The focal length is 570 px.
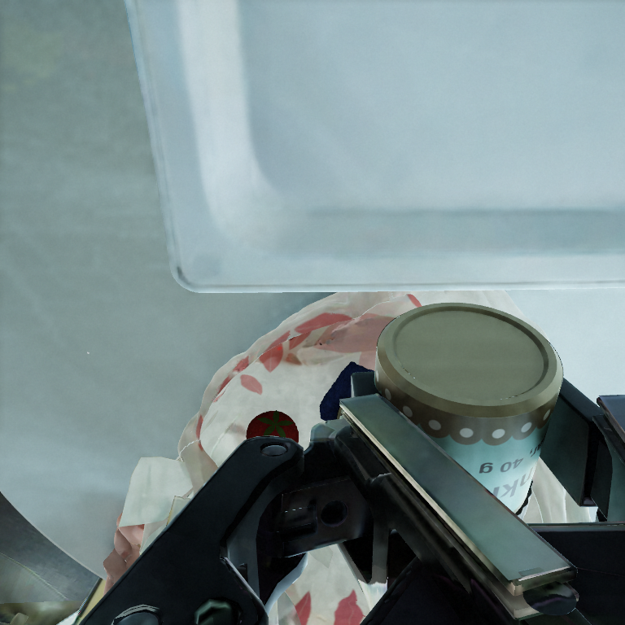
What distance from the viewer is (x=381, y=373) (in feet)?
0.469

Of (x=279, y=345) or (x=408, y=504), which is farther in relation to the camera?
(x=279, y=345)

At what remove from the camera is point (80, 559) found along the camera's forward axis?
25.42 inches

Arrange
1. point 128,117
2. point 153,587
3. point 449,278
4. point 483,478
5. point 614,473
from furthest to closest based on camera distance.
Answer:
1. point 128,117
2. point 449,278
3. point 483,478
4. point 614,473
5. point 153,587

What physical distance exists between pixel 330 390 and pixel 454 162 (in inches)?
11.74

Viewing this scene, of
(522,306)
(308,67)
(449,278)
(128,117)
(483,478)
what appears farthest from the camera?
(522,306)

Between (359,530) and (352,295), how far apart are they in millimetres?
286

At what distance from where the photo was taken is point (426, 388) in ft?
0.435

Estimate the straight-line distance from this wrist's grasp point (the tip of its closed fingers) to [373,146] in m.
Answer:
0.111

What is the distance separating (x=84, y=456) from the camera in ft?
1.804

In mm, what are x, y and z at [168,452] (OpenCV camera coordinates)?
(-139, 135, 549)

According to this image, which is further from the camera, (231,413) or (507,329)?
(231,413)

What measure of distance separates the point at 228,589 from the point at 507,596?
0.036 m

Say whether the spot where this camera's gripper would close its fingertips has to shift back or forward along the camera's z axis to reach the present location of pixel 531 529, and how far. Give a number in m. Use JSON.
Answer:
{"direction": "back", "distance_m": 0.093}

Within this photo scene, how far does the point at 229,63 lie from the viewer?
0.680 ft

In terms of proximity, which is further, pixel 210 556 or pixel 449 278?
pixel 449 278

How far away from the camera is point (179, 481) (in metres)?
0.406

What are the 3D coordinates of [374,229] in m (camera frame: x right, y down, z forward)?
(0.027, -0.036, 0.244)

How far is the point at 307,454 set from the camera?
0.399ft

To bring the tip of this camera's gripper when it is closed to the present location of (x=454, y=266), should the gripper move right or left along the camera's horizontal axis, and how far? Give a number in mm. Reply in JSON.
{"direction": "right", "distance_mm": 22}

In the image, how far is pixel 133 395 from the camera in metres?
0.507

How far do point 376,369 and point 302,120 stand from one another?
0.387 ft

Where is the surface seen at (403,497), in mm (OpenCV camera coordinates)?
(14, 29, 90)

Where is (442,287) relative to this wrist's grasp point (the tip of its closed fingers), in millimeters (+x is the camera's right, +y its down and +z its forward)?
(18, -37, 88)

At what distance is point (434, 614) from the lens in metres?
0.075

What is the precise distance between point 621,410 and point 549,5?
157 mm

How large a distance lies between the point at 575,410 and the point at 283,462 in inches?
2.84
